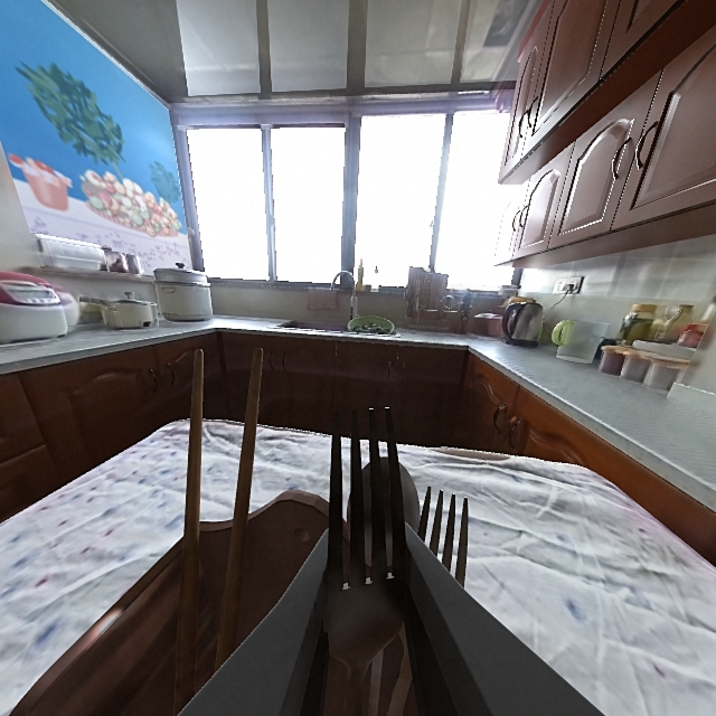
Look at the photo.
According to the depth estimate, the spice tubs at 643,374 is 67 centimetres from the camera.
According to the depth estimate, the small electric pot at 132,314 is 100 centimetres from the camera.
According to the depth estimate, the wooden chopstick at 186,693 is 10 centimetres from the camera.
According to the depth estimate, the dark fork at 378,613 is 6 centimetres from the camera.
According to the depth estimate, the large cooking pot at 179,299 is 127 centimetres from the camera.
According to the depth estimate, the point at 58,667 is 8 centimetres from the camera.
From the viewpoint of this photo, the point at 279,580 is 11 centimetres away.
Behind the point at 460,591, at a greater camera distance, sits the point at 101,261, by 115 centimetres.
